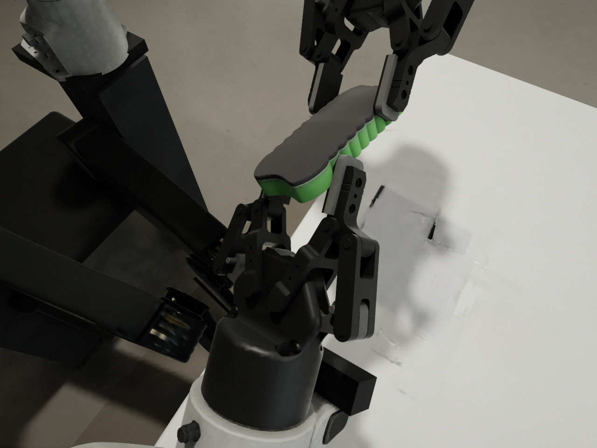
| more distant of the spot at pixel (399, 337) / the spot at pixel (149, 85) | the spot at pixel (149, 85) |
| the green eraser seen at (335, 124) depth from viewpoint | 24.6 centimeters |
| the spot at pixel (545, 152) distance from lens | 62.2 centimeters |
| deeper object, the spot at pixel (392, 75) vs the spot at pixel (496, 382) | the spot at pixel (496, 382) |
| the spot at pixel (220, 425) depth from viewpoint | 21.5 centimeters |
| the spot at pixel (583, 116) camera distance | 66.1 centimeters |
